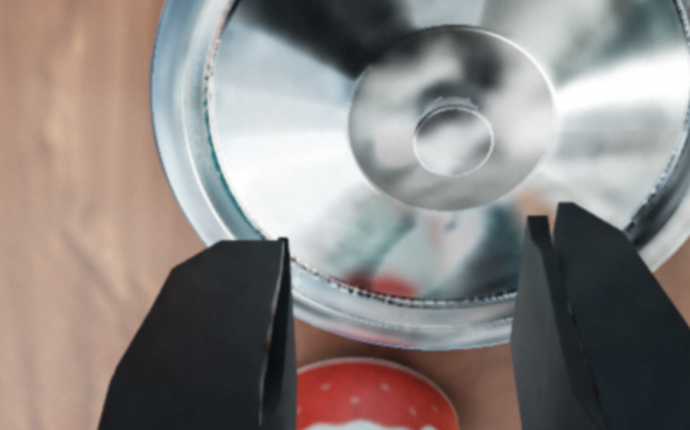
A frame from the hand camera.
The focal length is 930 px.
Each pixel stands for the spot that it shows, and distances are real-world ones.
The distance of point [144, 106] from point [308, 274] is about 0.04 metres.
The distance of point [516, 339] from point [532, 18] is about 0.05 metres.
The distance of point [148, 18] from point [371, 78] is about 0.04 metres.
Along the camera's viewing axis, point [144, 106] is 0.16 metres out.
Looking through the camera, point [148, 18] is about 0.15 metres away.
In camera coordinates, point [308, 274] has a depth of 0.18 metres.
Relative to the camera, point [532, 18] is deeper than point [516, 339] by 0.02 metres.
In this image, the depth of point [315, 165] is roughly 0.16 metres.
